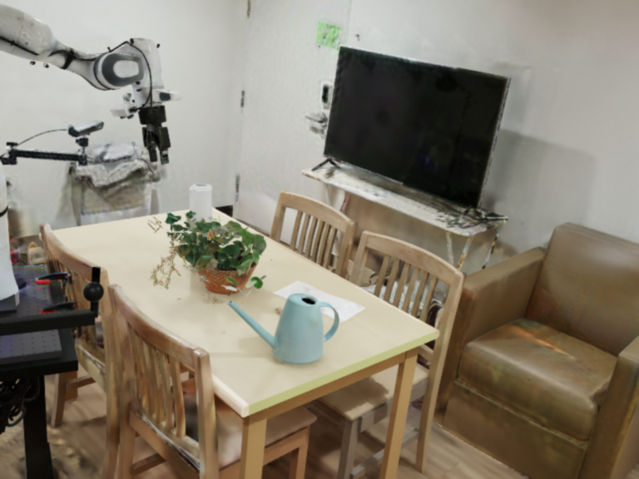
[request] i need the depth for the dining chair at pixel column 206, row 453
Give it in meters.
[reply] ~1.76 meters.
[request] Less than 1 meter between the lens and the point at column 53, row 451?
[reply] No.
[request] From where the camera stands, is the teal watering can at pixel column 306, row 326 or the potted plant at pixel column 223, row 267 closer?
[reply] The teal watering can.
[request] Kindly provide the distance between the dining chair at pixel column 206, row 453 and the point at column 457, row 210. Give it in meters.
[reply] ~2.04 meters.
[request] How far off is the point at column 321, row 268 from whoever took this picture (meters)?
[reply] ~2.47 meters.
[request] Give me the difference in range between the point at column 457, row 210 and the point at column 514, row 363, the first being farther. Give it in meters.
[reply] ~0.78 meters.
